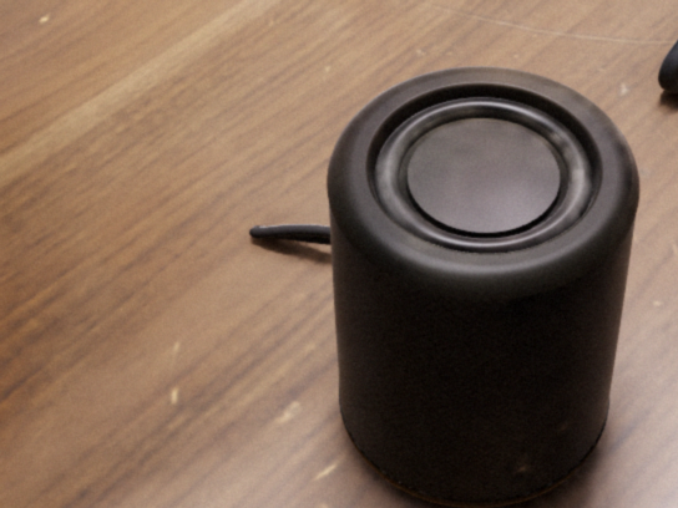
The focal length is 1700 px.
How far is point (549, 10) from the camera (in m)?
0.624
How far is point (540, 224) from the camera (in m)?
0.423
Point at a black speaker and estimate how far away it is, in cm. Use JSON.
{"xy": [507, 186], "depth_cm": 43.2}
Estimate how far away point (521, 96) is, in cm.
45.1
